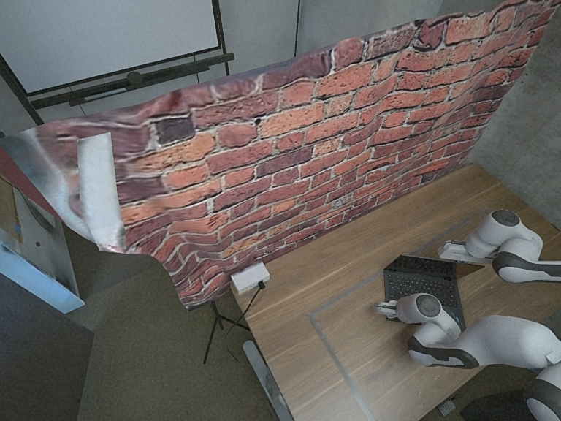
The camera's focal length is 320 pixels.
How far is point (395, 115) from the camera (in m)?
1.10
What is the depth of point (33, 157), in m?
0.56
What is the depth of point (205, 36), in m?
2.11
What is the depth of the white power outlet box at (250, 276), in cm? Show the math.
True size ≈ 14.1 cm
Edge pixels: (234, 285), (266, 269)
Size in the image = sqrt((266 - 234)^2 + (285 - 269)^2) = 36 px
Distance = focal length * true size / size in the image = 320 * 14.1 / 36 = 125.3 cm
